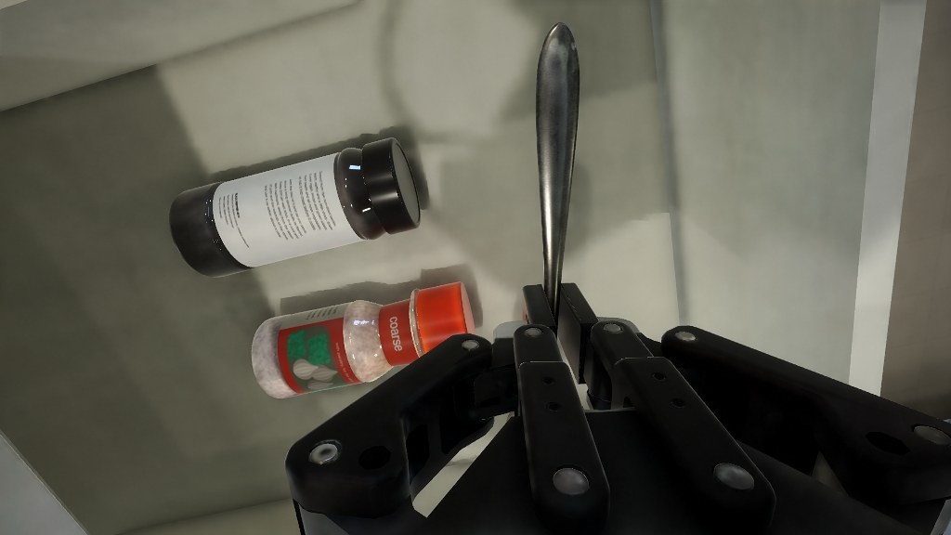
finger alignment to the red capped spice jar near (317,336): 4 inches left, then 1 inch down
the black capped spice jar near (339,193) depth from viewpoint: 7 inches
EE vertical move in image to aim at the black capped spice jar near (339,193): up
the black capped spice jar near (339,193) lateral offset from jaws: 3 inches left
